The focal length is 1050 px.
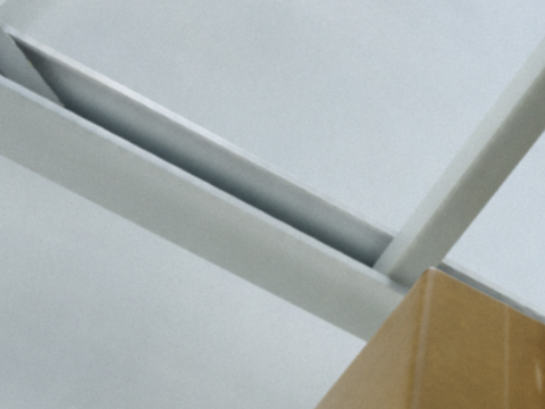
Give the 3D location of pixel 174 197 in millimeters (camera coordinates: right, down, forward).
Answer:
(-41, -3, 439)

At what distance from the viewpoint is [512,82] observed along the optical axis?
0.42m

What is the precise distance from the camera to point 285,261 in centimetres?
44.7

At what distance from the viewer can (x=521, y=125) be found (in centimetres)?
40.0

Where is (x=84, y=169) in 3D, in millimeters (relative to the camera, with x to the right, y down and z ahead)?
(-78, -14, 439)

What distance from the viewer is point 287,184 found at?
0.48 metres

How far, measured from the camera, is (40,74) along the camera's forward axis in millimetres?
470

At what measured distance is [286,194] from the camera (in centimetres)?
48.2

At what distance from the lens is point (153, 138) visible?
0.48 m

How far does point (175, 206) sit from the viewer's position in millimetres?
441

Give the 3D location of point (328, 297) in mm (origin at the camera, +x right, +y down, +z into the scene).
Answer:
(24, 40, 453)

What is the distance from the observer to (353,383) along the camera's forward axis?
0.31 metres

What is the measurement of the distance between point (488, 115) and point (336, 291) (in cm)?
9.9
